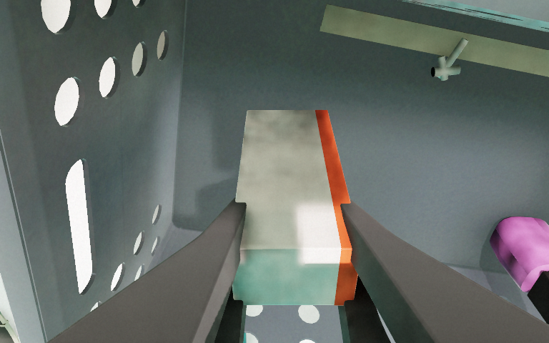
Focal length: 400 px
What is the true 3D distance from the purple nail polish bottle at (x=513, y=241) to the crossing grey cylinders at (x=443, y=67), in centimetres? Digits only.
=> 10.8
What is the true 3D distance from point (x=486, y=98) to point (x=322, y=225), in centimetres? Digits only.
=> 13.6
What is the true 3D distance from point (x=103, y=314) to point (x=41, y=126), in centimetres? Digits only.
=> 5.6
What is the true 3D distance from point (x=278, y=28) to point (x=44, y=219), in centimetres? Digits only.
=> 11.7
Point (x=322, y=225) and the purple nail polish bottle at (x=513, y=241): which one is nearer to the camera?
=> point (x=322, y=225)
From where the camera is, is point (x=44, y=219) the more distant one compared to the crossing grey cylinders at (x=443, y=67)?
=> No.
what depth is point (x=297, y=97) at
Measure in centimetres. Digits only.
=> 18.9
Judge whether point (x=278, y=28) lies more than 29 cm away from the camera.
=> No.
